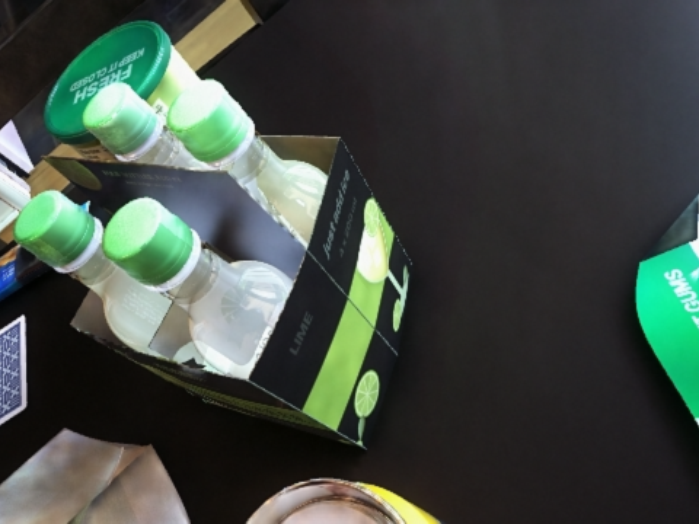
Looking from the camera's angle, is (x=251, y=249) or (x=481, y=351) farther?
(x=481, y=351)

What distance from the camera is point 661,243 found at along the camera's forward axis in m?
0.286

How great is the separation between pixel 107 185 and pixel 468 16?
29.3cm

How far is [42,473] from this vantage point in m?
0.290

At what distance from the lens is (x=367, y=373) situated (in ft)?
0.957

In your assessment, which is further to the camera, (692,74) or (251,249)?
(692,74)

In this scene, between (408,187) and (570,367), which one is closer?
(570,367)

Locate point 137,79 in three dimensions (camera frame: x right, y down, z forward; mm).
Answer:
(-114, -98, 321)

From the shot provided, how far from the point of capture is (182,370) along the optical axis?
9.50 inches

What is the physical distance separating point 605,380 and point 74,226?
0.230m

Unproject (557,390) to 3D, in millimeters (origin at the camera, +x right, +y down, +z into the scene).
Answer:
(93, 58, 279)

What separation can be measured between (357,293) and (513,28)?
0.235 m

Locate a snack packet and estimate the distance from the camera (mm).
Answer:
[15, 274], 483 mm

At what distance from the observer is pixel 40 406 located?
41.3 cm

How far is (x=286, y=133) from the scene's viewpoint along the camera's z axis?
44.8cm

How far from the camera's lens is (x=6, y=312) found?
0.485m

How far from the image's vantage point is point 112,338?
0.291m

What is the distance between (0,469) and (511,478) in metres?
0.336
